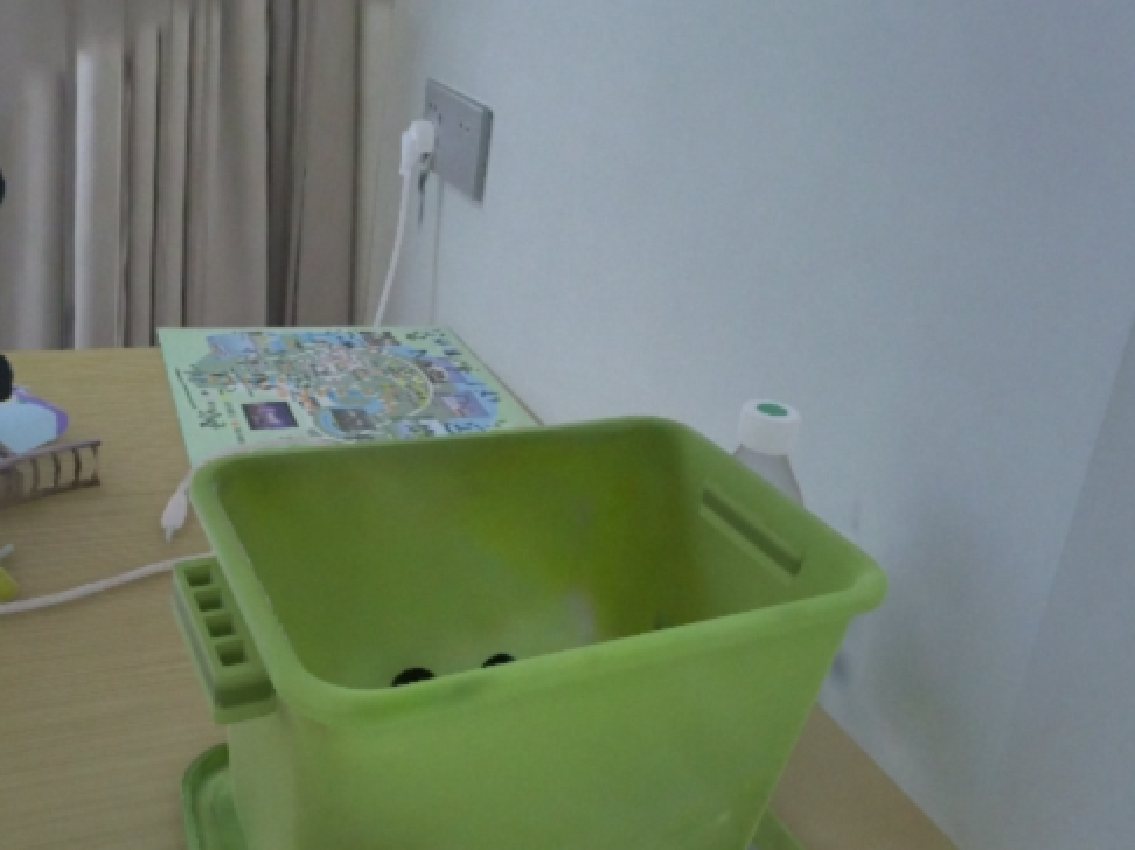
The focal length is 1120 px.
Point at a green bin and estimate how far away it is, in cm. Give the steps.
Pixel: (711, 643)
Opposite edges: (179, 632), (845, 632)
Apparent span = 845 - 179 = 666 px
Physical span: about 26.4 cm
Distance from the camera = focal length * physical span / apparent span = 1120 * 26.4 / 666 = 44.4 cm
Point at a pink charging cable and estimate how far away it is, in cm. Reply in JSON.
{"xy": [5, 610], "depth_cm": 63.8}
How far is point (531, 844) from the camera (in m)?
0.433
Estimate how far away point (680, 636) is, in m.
0.412
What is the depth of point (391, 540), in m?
0.542
